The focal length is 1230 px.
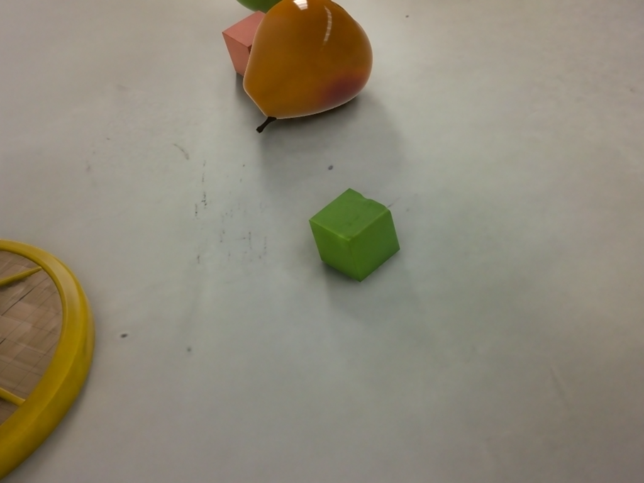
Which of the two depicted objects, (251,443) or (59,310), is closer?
(251,443)

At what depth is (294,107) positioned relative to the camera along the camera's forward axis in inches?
32.46

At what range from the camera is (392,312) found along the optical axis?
69.1cm

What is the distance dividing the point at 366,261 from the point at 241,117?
204 millimetres

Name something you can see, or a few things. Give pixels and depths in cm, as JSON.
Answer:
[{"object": "orange toy fruit", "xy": [292, 66], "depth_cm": 80.5}, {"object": "green cube", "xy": [353, 241], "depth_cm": 69.5}]

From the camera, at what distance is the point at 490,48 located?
0.864 meters

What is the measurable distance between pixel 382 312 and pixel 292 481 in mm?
120

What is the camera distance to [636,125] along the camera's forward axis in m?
0.765

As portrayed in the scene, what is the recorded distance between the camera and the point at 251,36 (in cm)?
87.8

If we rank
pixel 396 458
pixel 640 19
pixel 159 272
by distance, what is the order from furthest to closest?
pixel 640 19, pixel 159 272, pixel 396 458

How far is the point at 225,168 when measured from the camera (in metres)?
0.828

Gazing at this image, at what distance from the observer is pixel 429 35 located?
0.893 m

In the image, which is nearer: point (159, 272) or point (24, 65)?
point (159, 272)

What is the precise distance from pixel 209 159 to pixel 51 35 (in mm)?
260

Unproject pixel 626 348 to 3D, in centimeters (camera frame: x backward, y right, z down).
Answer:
(-63.4, 15.7, 5.5)

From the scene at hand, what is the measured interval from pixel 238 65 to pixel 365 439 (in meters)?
0.370

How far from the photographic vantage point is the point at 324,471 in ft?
2.029

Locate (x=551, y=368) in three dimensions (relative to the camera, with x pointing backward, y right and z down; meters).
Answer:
(-0.635, 0.119, 0.066)
